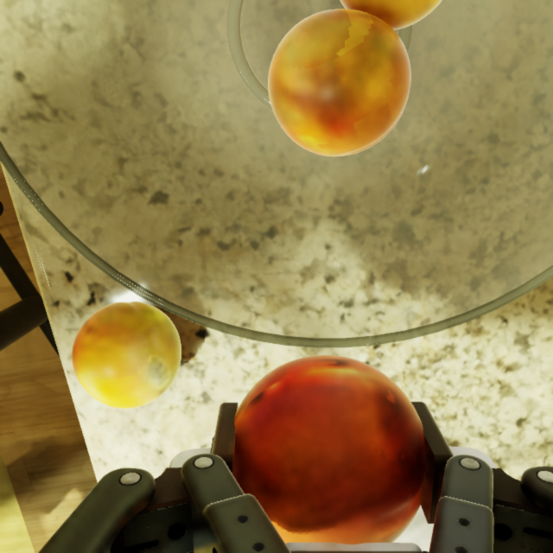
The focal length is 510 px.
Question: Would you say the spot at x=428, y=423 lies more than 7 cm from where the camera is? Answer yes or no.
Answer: Yes

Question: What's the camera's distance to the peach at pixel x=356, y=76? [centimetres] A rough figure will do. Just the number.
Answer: 21

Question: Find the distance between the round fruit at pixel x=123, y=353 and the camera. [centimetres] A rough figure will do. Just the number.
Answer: 27

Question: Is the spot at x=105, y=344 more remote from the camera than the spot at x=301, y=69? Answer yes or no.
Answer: Yes

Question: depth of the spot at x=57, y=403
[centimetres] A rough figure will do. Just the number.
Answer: 135

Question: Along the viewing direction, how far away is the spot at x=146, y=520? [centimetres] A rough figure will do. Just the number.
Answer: 13

